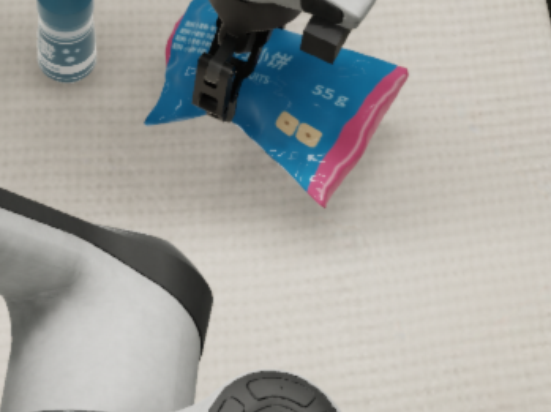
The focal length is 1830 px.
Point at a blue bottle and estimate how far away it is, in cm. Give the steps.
Pixel: (56, 48)
Endpoints: (37, 27), (94, 25)
Apparent size = sqrt((94 - 37)^2 + (27 - 25)^2) = 57 px
Physical size ≈ 4.3 cm
Depth = focal length * physical size / apparent size = 1830 * 4.3 / 57 = 138.1 cm
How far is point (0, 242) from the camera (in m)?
0.855
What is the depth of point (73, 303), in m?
0.906
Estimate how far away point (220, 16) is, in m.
1.286
